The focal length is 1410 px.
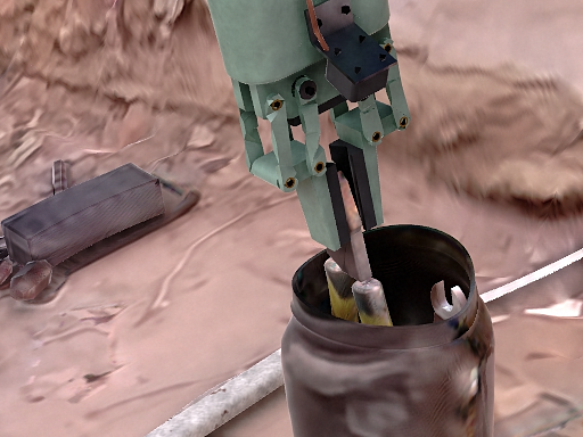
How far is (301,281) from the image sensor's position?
845 mm

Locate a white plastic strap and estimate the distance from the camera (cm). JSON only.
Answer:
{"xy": [577, 256], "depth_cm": 108.6}

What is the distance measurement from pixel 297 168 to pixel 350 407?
149 mm

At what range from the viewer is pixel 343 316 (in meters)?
0.831

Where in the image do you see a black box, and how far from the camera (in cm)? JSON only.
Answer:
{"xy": [91, 199], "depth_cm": 125.1}

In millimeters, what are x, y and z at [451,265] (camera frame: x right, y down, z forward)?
(98, 29, 861)

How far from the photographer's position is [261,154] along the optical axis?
29.75 inches

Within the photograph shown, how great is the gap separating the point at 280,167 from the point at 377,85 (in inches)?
2.65

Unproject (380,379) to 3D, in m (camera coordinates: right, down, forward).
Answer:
(0.050, 0.090, 0.788)

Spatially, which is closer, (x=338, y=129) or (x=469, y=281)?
(x=338, y=129)

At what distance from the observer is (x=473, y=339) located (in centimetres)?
80.4

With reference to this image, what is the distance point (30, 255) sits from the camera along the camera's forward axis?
1213 mm

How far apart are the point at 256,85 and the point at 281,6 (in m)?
0.043

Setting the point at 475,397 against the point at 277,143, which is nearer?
the point at 277,143

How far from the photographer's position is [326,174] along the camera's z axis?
0.756 m

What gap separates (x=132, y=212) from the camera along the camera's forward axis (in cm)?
127.1

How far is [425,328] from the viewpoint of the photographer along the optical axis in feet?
2.546

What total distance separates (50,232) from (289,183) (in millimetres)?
521

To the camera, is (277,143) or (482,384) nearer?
(277,143)
